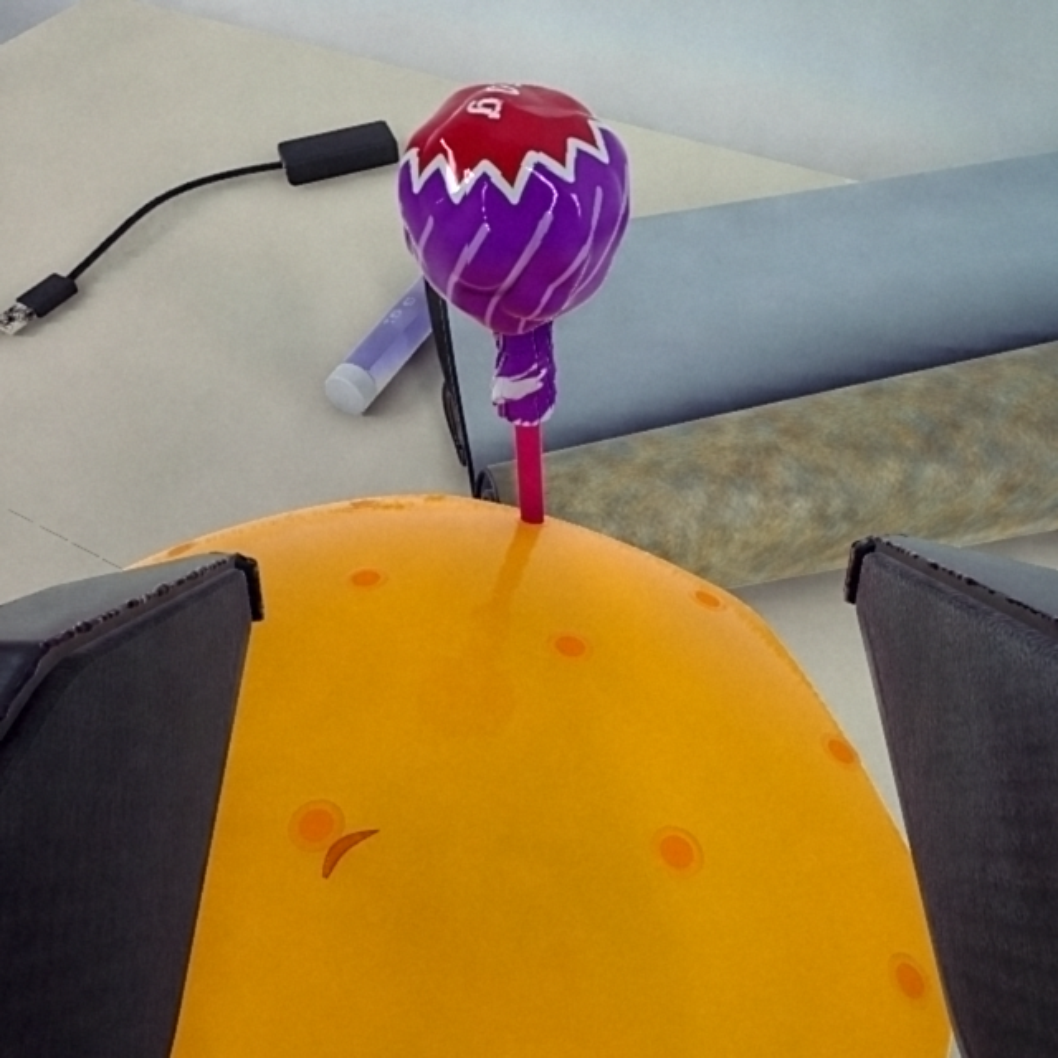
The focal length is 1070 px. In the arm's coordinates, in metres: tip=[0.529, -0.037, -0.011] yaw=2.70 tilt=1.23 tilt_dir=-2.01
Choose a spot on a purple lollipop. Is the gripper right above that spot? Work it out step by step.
Purple lollipop: pixel (543, 177)
Spot straight below the gripper: (549, 868)
Offset right in the image: about 0.001 m
Offset up in the image: about 0.056 m
Image right, in the arm's axes = (cos(yaw), sin(yaw)) = (cos(2.70), sin(2.70)) = (-0.904, 0.427)
Image up, in the arm's axes = (-sin(yaw), cos(yaw)) = (-0.427, -0.904)
Move = offset right * image right + offset up * image up = 0.001 * (-0.904, 0.427) + 0.056 * (-0.427, -0.904) = (-0.025, -0.050) m
Target = tip + move = (0.529, -0.037) + (-0.025, -0.050) = (0.504, -0.087) m
Distance to move = sqrt((-0.025)^2 + (-0.050)^2) = 0.056 m
Lined up (within 0.02 m)? 0.056 >= 0.02, so no
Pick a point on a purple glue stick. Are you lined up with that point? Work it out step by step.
Purple glue stick: pixel (392, 331)
Spot straight below the gripper: (549, 868)
Offset right in the image: about -0.069 m
Offset up in the image: about 0.338 m
Image right, in the arm's axes = (cos(yaw), sin(yaw)) = (cos(2.70), sin(2.70)) = (-0.904, 0.427)
Image up, in the arm's axes = (-sin(yaw), cos(yaw)) = (-0.427, -0.904)
Move = offset right * image right + offset up * image up = -0.069 * (-0.904, 0.427) + 0.338 * (-0.427, -0.904) = (-0.082, -0.335) m
Target = tip + move = (0.529, -0.037) + (-0.082, -0.335) = (0.447, -0.372) m
Distance to move = sqrt((-0.082)^2 + (-0.335)^2) = 0.345 m
Lined up (within 0.02 m)? 0.345 >= 0.02, so no
